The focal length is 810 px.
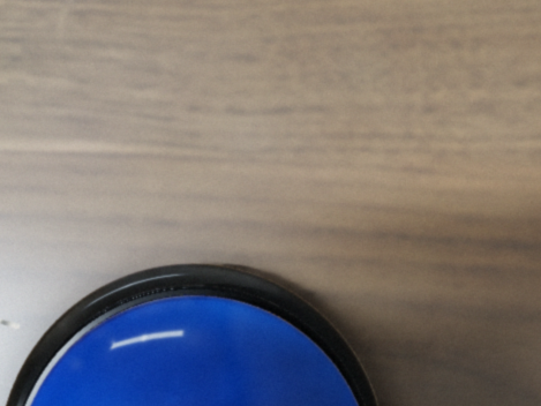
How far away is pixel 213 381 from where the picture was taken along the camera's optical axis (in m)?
0.15

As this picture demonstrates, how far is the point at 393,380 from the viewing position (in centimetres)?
19.8

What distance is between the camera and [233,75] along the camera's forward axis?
20.4cm

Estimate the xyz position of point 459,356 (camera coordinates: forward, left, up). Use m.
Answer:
(0.201, -0.046, -0.038)

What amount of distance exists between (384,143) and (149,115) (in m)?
0.06

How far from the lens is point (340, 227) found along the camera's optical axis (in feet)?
0.66

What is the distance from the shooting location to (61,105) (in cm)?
19.8

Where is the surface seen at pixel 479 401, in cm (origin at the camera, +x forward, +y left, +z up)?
(20.0, -5.1, -4.9)

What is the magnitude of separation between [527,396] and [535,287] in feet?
0.09

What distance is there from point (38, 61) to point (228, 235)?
0.06 m

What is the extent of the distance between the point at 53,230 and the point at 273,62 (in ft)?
0.23

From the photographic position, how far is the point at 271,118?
204 millimetres

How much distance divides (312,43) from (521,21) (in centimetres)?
5.4

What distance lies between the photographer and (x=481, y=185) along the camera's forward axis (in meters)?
0.21

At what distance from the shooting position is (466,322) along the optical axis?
7.97 inches

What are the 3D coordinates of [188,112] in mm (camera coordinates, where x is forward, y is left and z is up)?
(202, 21, 22)

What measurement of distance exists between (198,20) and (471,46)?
0.227 feet

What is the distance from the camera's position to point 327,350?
0.17 metres
